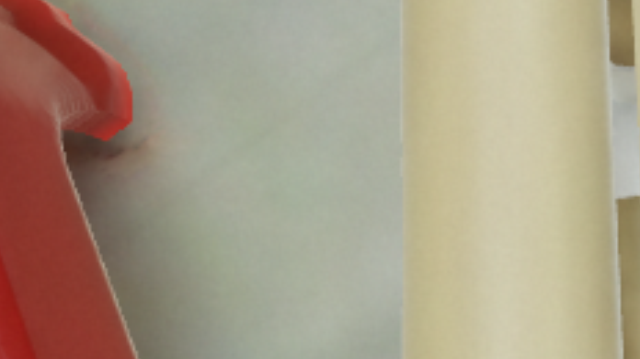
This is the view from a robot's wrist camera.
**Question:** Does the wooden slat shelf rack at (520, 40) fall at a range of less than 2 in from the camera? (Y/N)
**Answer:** N

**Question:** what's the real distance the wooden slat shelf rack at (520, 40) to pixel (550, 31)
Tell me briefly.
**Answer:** Straight-line distance, the wooden slat shelf rack at (520, 40) to pixel (550, 31): 0.1 in.

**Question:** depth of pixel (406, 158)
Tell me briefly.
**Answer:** Relative to the camera, pixel (406, 158) sits at a depth of 5.2 in.

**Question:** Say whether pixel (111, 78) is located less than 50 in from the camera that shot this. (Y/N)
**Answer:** Y

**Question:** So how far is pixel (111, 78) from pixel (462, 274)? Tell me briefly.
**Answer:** The vector from pixel (111, 78) to pixel (462, 274) has a length of 15.1 in.

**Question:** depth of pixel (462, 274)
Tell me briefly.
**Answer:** In camera coordinates, pixel (462, 274) has a depth of 4.9 in.

